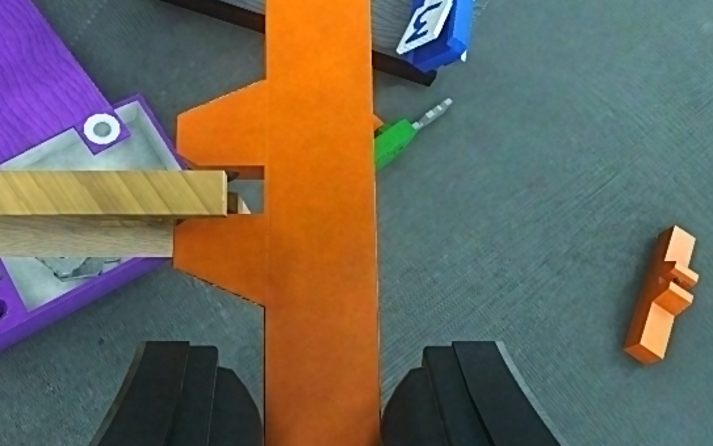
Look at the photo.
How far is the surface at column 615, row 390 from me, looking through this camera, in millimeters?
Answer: 456 millimeters
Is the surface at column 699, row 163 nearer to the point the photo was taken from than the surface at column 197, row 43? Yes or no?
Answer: no
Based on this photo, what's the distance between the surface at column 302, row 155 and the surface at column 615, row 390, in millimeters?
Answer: 403 millimeters
